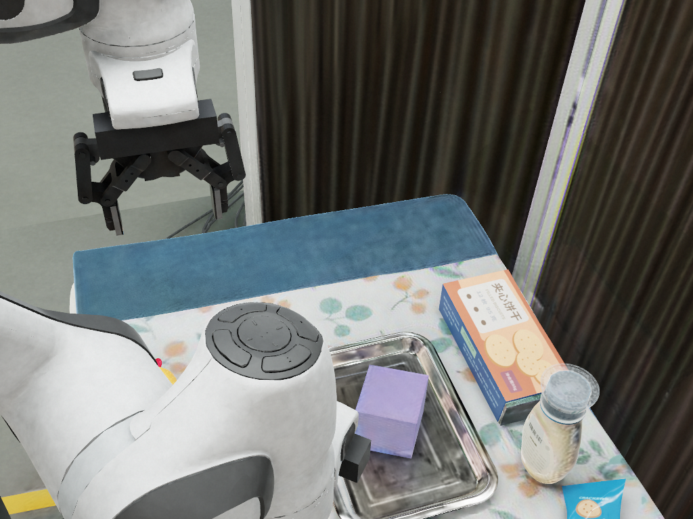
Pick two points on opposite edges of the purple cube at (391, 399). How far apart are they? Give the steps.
Real span ~ 9.7 cm
Edge pixels: (381, 452), (397, 369)
Apparent span = sqrt((397 - 381)**2 + (452 - 369)**2) = 85 px
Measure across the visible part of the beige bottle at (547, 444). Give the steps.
Real span ~ 6.6 cm
Edge pixels: (522, 434), (577, 456)
Apparent span = sqrt((577 - 522)**2 + (456 - 434)**2) = 59 px
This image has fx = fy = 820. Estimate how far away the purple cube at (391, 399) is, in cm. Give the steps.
Depth = focal length * real span / apparent span = 820 * 9.7 / 85 = 93.6 cm
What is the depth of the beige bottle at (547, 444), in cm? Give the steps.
Depth = focal length * real span / apparent span = 820 * 6.6 / 59 = 91.7 cm
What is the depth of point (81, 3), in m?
0.56
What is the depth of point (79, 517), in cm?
44.9
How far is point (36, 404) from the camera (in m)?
0.49
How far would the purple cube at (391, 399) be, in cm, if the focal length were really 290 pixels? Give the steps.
Depth = focal length * real span / apparent span = 290 * 9.7 / 85 = 33.1 cm
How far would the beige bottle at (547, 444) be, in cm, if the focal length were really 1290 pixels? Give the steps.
Depth = focal length * real span / apparent span = 1290 * 6.6 / 59 = 144.3 cm
